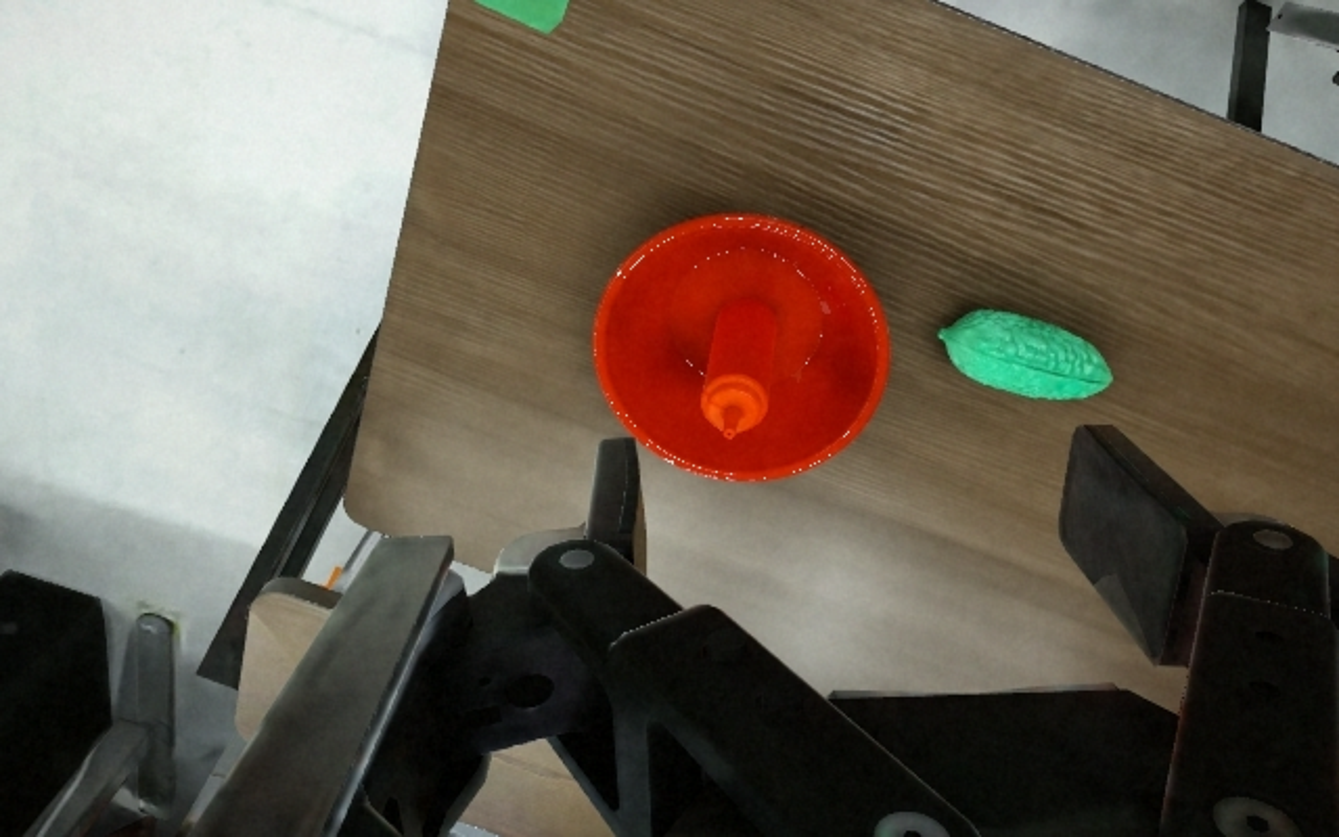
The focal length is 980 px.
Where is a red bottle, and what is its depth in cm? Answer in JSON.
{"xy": [731, 398], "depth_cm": 49.0}
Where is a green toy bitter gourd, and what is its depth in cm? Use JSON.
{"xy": [1068, 365], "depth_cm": 52.0}
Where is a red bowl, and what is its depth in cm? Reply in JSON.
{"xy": [816, 363], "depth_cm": 57.2}
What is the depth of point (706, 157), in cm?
53.0
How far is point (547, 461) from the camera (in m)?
0.646
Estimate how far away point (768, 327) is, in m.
0.544
